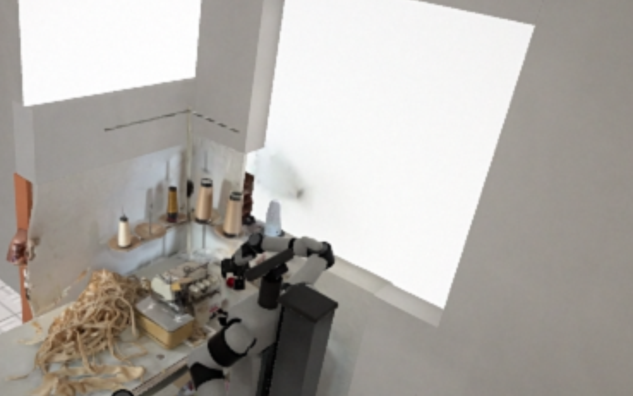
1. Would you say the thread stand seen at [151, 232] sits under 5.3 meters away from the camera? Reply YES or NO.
YES.
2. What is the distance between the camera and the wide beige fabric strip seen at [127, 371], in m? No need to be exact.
1.9 meters.
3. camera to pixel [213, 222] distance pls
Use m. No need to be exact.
2.5 meters.
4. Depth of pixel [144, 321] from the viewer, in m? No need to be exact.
2.1 meters.
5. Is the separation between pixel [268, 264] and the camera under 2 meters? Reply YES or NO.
YES.
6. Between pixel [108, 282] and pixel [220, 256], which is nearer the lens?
Pixel [108, 282].
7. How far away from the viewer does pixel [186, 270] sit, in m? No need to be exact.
2.2 meters.
